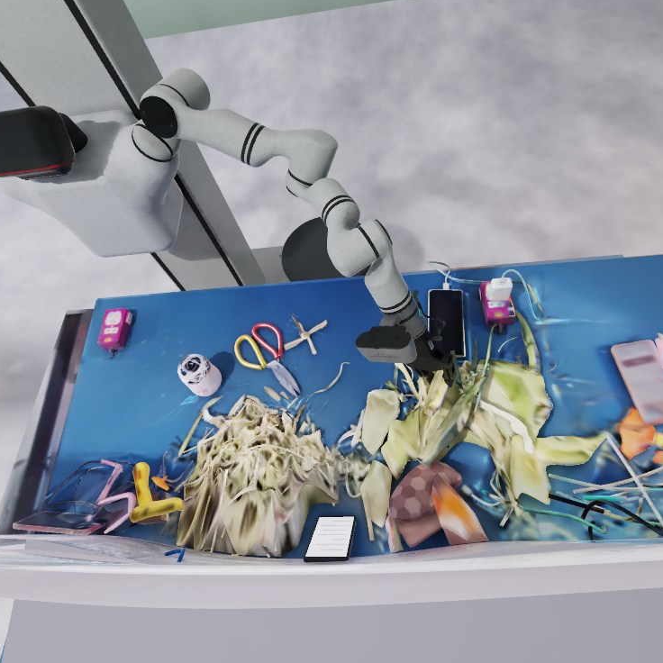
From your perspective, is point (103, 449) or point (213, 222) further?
point (213, 222)

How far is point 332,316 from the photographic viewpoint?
1.128 m

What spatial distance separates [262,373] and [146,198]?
43.9cm

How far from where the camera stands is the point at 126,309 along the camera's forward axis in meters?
1.196

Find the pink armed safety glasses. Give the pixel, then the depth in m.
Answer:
[93, 482], 0.993 m

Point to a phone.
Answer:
(81,528)

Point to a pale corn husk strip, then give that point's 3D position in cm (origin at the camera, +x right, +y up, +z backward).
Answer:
[516,427], at (34.8, -18.0, -89.6)

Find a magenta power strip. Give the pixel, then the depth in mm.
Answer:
(494, 314), 1026 mm

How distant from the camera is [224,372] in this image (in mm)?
1106

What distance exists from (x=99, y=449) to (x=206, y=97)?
0.772 meters

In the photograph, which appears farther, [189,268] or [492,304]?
[189,268]

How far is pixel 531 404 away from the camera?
939 mm

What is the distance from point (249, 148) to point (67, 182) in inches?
14.38

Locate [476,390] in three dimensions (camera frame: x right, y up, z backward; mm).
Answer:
(281, -114, -918)

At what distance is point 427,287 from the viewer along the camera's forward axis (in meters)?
1.124

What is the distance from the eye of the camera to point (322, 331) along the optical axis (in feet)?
3.659

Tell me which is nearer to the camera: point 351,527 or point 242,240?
point 351,527

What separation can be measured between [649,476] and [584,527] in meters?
0.157

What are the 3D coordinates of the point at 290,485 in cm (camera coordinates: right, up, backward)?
(-7.8, -29.4, -91.7)

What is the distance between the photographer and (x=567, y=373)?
979 millimetres

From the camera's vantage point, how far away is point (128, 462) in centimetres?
99.7
